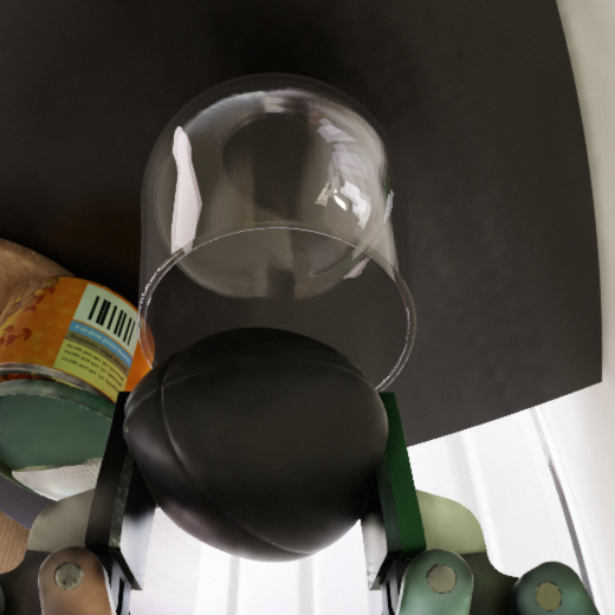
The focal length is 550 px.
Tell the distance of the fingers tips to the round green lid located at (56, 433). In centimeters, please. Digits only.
14.0
